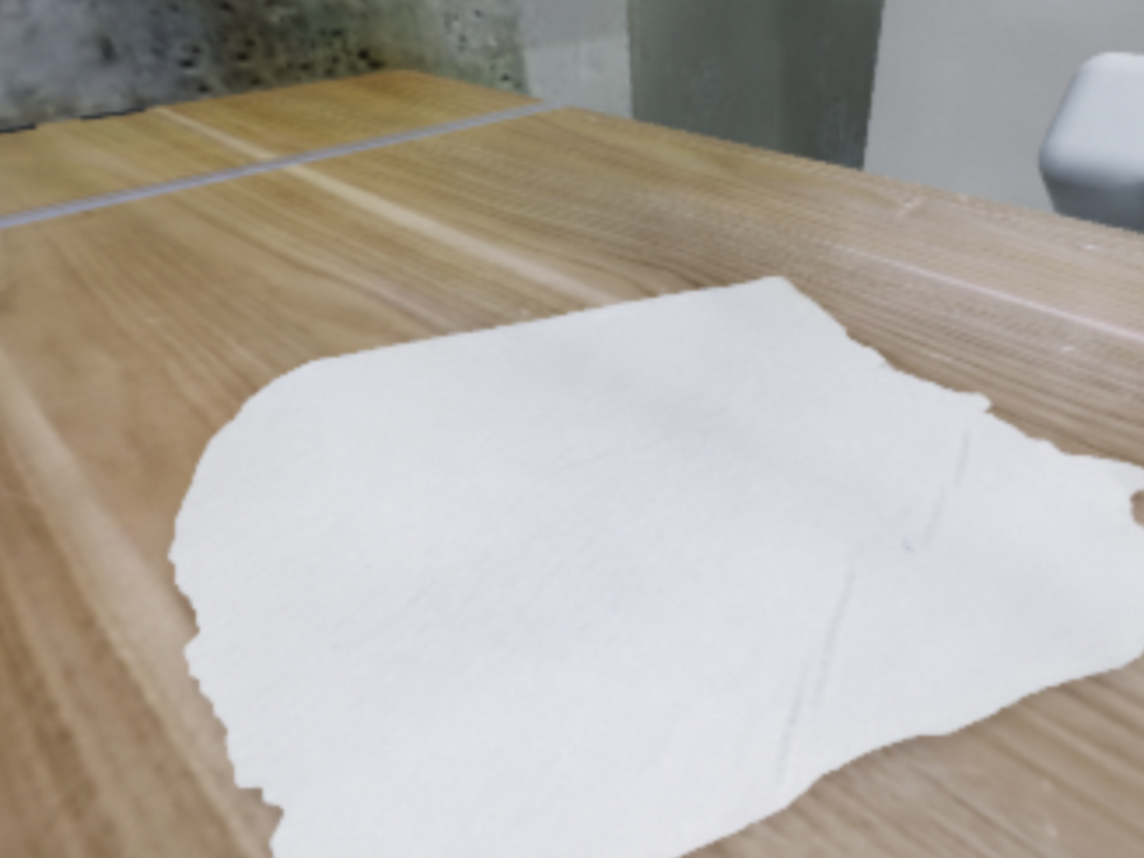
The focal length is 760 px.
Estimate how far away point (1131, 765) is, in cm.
13.5
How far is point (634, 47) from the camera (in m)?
0.885
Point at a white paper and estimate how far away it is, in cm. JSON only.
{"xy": [526, 712], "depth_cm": 14.2}
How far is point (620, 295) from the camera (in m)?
0.296
